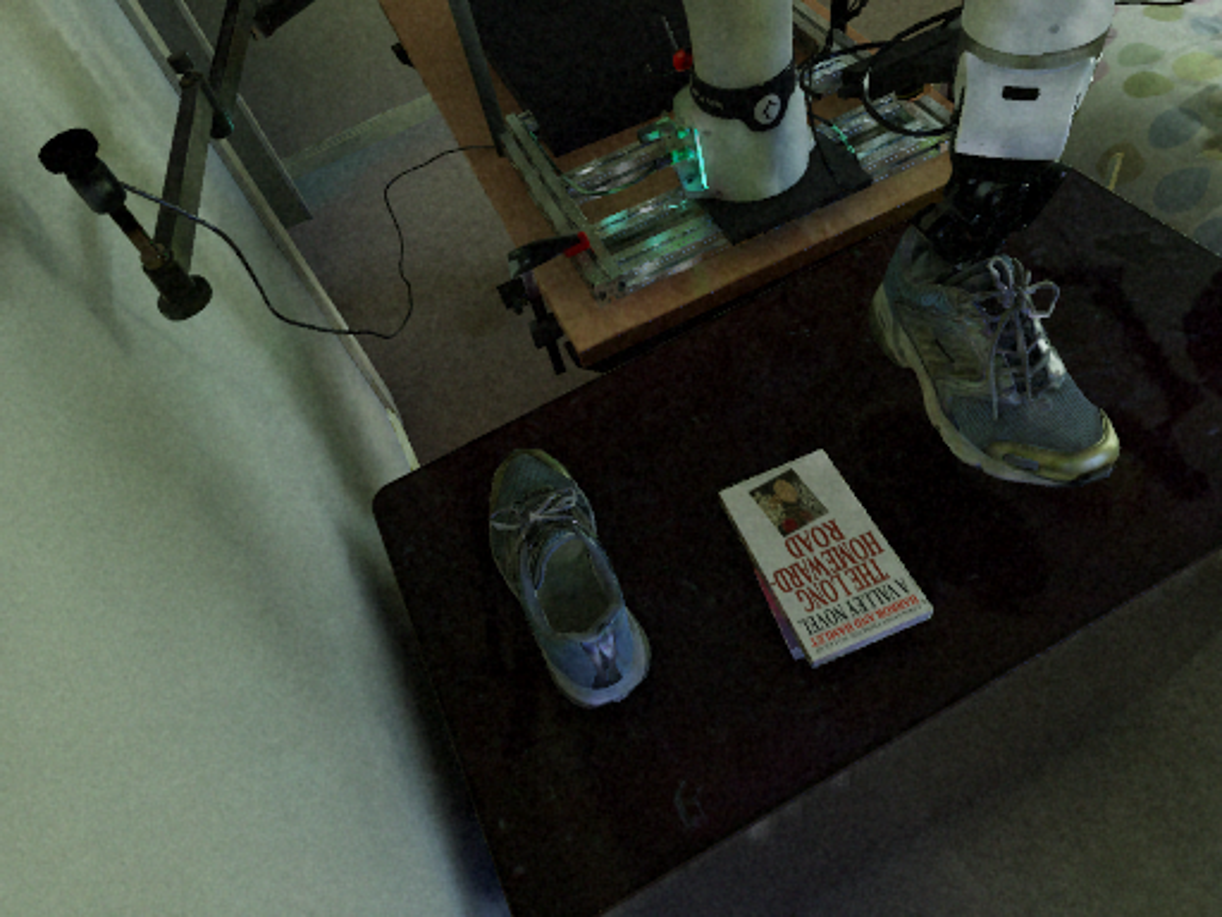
Prompt: How much is the width of the blue grey trainer located at [533, 528]? A rough figure will do. Tell me briefly.
Response: The blue grey trainer located at [533, 528]: about 9 cm.

Prompt: width check, the white paperback book located at [836, 614] vs 20 cm: is it wider
Write 1 for yes and 0 for no.
Response: 0

Prompt: how long the white paperback book located at [836, 614] in real life
A rough figure will do. Tell me briefly.
Response: Estimated 18 cm.

